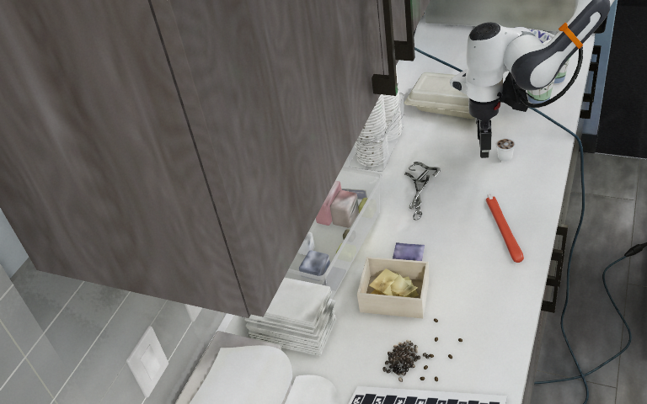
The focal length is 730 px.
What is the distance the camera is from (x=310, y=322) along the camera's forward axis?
147.8 cm

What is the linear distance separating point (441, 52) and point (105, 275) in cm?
169.1

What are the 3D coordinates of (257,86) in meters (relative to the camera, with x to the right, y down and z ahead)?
(-0.069, -0.121, 0.758)

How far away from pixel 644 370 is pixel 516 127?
980 millimetres

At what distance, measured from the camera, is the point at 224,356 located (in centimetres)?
138.0

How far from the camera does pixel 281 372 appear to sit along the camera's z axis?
1358 mm

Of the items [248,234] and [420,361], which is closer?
[248,234]

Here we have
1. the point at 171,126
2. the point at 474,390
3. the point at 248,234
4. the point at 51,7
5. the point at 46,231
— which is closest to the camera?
the point at 51,7

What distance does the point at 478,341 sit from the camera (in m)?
1.525

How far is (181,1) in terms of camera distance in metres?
0.605

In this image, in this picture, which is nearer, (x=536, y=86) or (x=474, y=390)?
(x=474, y=390)

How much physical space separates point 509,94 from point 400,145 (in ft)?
1.221

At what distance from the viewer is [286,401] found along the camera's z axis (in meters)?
1.459

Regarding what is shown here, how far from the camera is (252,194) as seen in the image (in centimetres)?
78.5

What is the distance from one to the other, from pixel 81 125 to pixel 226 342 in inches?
30.32

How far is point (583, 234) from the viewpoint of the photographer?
9.366ft

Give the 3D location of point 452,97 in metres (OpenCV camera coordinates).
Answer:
(0.365, -0.296, 2.056)
